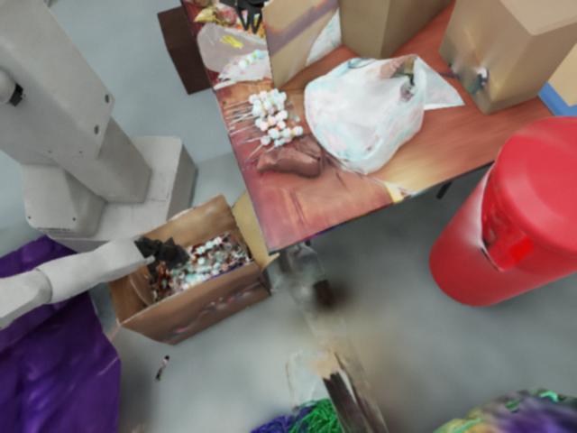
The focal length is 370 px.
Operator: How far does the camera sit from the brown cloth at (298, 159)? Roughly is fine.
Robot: 41 in
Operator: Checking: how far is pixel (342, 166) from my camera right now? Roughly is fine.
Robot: 43 in
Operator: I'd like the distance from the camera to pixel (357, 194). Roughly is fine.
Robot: 42 in
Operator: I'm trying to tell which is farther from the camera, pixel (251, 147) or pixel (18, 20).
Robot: Pixel (251, 147)
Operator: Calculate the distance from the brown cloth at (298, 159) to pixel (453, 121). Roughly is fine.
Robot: 20 in
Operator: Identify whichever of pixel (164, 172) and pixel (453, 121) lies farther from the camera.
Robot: Pixel (164, 172)
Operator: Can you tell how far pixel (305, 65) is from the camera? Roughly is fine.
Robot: 49 in
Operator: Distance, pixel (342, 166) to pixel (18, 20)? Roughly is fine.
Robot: 34 in
